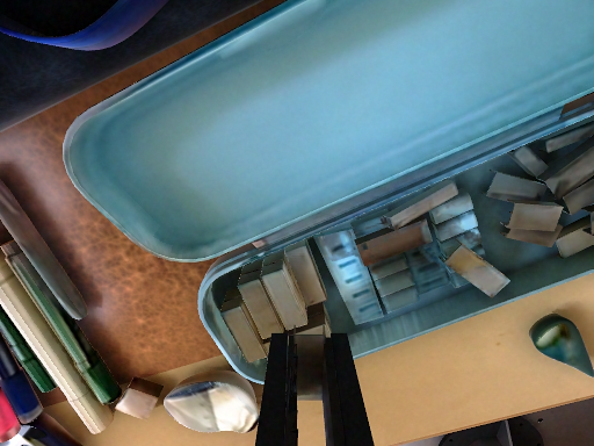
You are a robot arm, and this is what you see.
The range from the camera to the tan staple strip at pixel <456, 261> is 16.4 centimeters.
The camera sees the point at <209, 101> at a depth of 12.4 centimeters.
The actual distance between the tan staple strip at pixel <456, 261> and the point at <567, 208> is close to 5.8 centimeters.
The distance from the camera to the point at <593, 333> is 20.1 centimeters.
Depth-wise, of the point at <567, 208> and the point at <186, 59>, the nearer is the point at <186, 59>.
Relative to the camera, the point at <367, 344> is deeper than the point at <515, 128> by 4.4 centimeters.
The distance between the lens and the point at <164, 329> is 19.8 centimeters.
